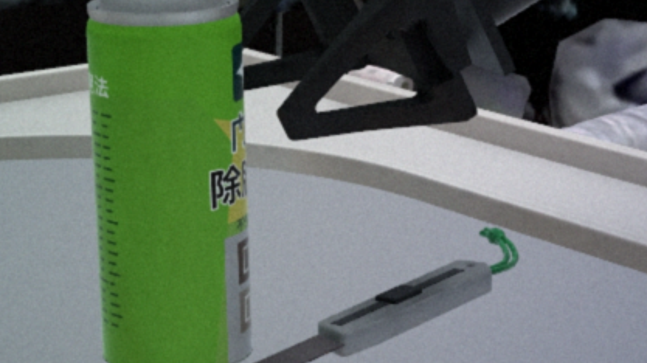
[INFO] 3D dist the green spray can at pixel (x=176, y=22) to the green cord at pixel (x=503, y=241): 286 mm
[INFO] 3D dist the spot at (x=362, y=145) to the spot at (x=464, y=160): 75 mm
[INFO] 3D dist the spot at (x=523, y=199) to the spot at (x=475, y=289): 178 mm
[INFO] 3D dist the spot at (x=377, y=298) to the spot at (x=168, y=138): 144 mm
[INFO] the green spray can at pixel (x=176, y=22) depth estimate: 929 mm
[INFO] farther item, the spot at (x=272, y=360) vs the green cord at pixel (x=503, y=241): the green cord at pixel (x=503, y=241)
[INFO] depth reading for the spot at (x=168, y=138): 938 mm
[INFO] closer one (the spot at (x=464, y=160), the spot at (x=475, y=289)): the spot at (x=475, y=289)
